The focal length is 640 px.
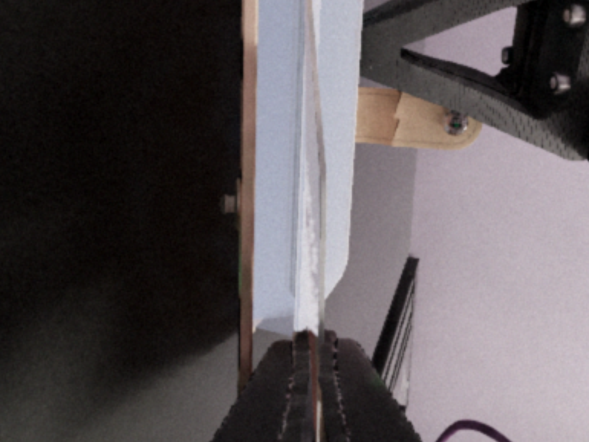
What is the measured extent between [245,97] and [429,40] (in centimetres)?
53.9

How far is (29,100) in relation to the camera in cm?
8.9

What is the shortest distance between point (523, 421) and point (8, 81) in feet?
2.39

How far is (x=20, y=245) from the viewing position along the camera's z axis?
0.09 metres

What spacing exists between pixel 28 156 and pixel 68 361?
0.04 metres

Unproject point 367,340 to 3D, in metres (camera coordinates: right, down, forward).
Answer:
(0.047, 0.077, 0.411)

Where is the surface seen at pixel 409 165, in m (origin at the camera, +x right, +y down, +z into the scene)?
(0.092, -0.044, 0.514)

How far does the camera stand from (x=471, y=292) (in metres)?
0.67

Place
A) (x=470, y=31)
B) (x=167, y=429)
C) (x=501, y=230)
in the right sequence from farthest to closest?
(x=501, y=230) → (x=470, y=31) → (x=167, y=429)

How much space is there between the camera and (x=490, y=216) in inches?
24.84

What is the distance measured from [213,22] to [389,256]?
34.1 cm

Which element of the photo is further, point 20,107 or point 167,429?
point 167,429

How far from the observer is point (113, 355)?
0.385 feet

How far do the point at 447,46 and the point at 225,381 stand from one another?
0.48m

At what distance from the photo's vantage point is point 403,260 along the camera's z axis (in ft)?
1.81

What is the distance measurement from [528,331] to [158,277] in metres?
0.61

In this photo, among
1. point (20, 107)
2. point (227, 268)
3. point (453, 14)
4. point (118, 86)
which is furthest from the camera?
point (453, 14)

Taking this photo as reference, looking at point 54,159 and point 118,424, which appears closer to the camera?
point 54,159

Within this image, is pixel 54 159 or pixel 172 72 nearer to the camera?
pixel 54 159

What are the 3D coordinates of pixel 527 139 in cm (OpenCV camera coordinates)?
(7.4, -2.6, 20.4)

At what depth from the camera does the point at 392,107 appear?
0.24 m

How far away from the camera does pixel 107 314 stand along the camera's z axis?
0.374ft

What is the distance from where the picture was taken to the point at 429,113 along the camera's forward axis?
0.24 meters
